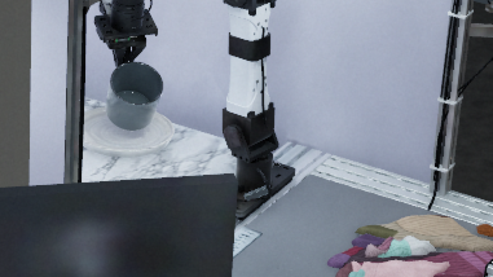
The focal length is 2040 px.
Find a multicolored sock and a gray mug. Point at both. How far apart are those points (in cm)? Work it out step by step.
Multicolored sock: pixel (382, 251), depth ≈ 336.9 cm
Gray mug: pixel (140, 82), depth ≈ 370.1 cm
Difference across the image ≈ 49.8 cm
Depth difference = 370.1 - 336.9 = 33.2 cm
Straight-line distance = √(difference across the image² + depth difference²) = √(49.8² + 33.2²) = 59.9 cm
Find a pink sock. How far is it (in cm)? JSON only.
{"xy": [408, 276], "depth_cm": 330.7}
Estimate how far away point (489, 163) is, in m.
5.369
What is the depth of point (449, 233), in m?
3.440
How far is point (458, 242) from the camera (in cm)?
341.5
